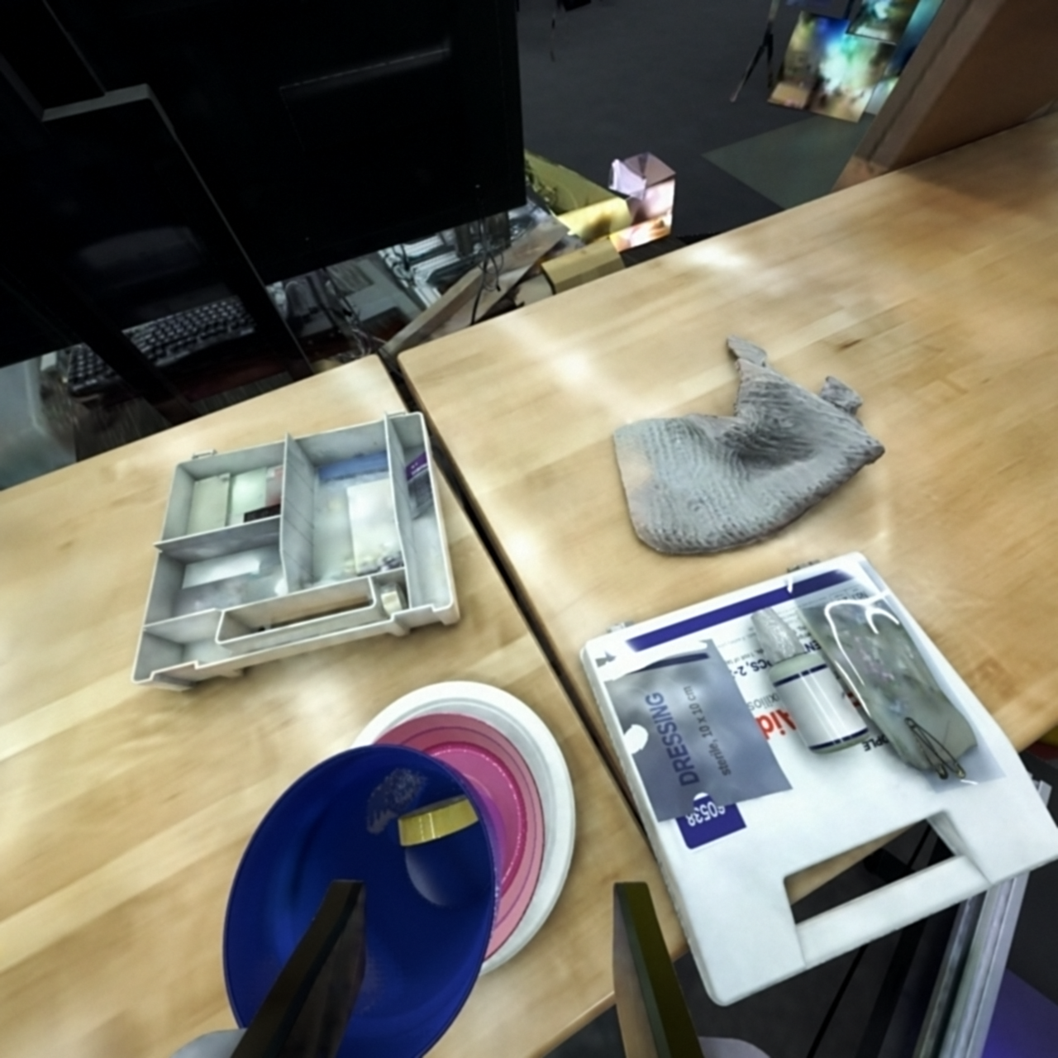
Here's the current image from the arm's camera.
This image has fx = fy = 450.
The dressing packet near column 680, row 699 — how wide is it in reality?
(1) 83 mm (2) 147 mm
(1)
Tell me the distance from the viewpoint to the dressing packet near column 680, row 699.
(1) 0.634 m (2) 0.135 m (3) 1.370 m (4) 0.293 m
(4)
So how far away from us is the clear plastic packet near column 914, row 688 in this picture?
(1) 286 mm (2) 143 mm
(1)
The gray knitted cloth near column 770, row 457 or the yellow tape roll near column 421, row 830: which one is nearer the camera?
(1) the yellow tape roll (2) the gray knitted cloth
(1)
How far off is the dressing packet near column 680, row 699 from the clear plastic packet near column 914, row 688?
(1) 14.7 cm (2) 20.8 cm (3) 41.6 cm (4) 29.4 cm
(1)
